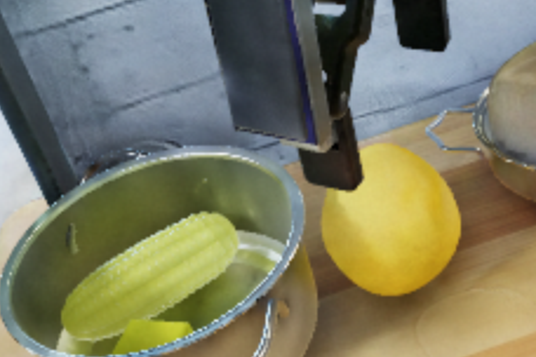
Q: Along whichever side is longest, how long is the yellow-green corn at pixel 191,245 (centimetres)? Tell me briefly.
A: It's about 9.0 cm long.
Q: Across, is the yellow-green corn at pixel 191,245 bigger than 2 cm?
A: yes
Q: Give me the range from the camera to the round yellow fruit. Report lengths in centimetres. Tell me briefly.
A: About 38.0 cm from the camera.
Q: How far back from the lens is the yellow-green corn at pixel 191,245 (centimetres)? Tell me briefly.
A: Estimated at 42.4 cm.
